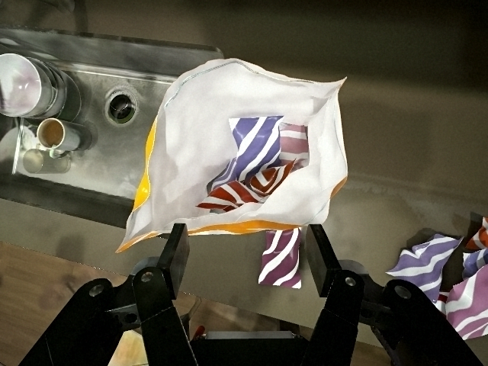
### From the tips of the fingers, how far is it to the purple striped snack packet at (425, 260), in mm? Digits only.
366

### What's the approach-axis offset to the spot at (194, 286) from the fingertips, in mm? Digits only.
205

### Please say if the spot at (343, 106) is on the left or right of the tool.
right

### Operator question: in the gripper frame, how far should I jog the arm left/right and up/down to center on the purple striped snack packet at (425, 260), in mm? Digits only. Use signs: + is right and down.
(278, 180)

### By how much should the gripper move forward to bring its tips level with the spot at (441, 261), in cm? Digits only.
15.4

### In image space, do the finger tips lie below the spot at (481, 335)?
no

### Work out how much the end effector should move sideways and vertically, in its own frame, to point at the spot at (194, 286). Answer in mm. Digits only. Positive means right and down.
(-98, 295)

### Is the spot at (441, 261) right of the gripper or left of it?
right

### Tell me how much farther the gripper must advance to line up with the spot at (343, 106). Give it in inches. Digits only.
12.6

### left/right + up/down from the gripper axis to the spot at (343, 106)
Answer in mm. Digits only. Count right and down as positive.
(174, -24)

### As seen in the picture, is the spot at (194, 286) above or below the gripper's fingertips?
below

